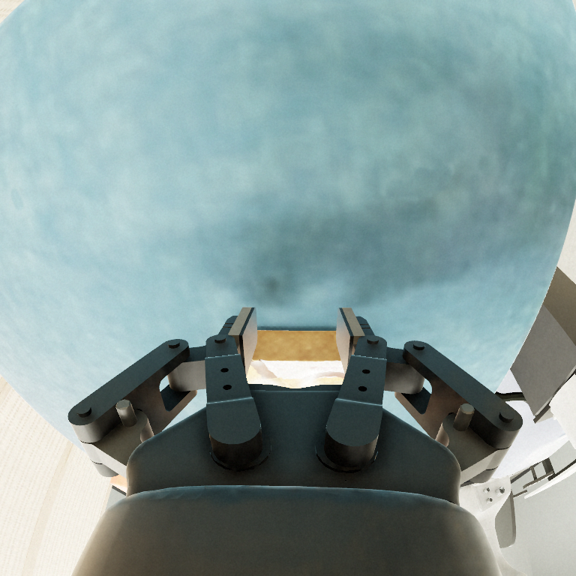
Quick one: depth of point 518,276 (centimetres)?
15.8
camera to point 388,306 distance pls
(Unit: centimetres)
17.6
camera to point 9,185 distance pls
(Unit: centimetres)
12.6
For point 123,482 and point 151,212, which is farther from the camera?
point 123,482
